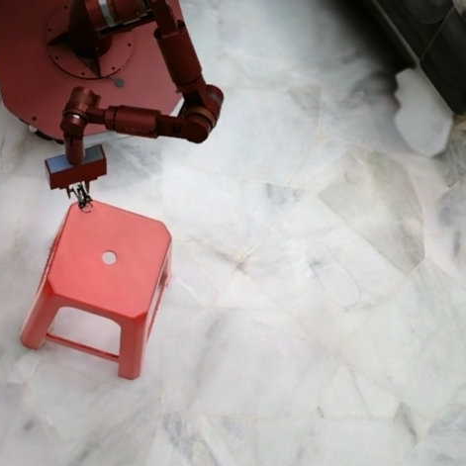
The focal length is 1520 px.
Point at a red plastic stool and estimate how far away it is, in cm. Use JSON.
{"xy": [79, 273], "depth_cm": 388.5}
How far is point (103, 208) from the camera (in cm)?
394.1
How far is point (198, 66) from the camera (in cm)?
334.7
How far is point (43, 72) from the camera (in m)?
4.252
